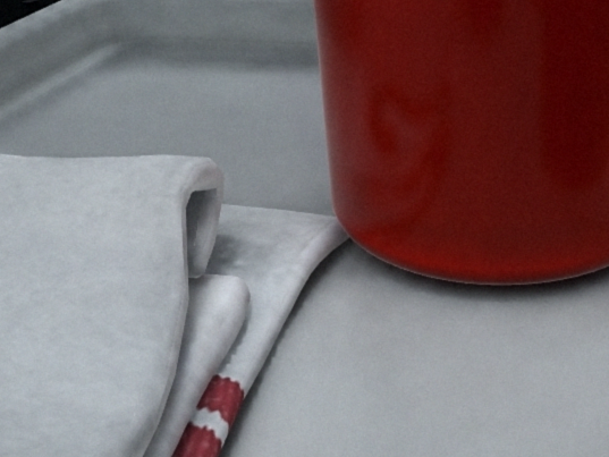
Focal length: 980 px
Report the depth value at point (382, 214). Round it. The camera is 8 in from point (382, 214).
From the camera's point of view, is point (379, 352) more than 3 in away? yes
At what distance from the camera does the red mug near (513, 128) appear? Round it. The depth is 7 in.
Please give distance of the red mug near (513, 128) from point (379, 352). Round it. roughly 2 in
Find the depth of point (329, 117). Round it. Close to 9 in.
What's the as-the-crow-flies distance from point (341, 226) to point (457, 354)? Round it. Around 2 in.
